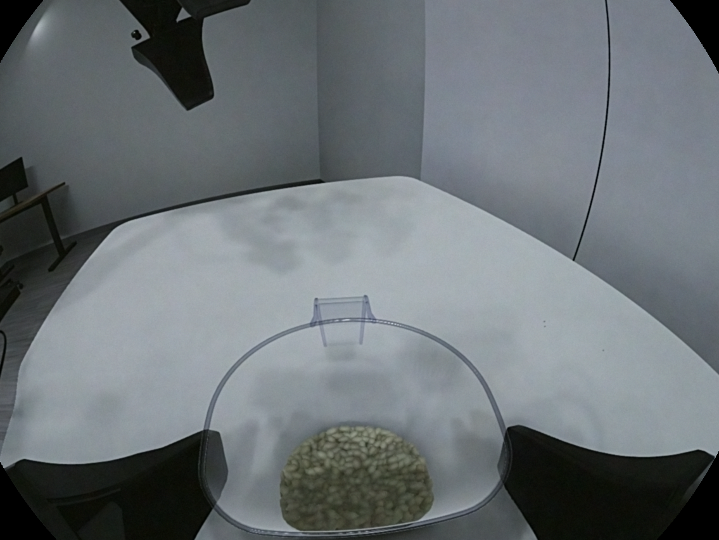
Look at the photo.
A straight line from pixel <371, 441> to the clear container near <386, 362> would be 4.4 cm long.
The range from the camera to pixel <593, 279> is 23.7 cm.
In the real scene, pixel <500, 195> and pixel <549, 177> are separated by 10.3 cm, point to point.
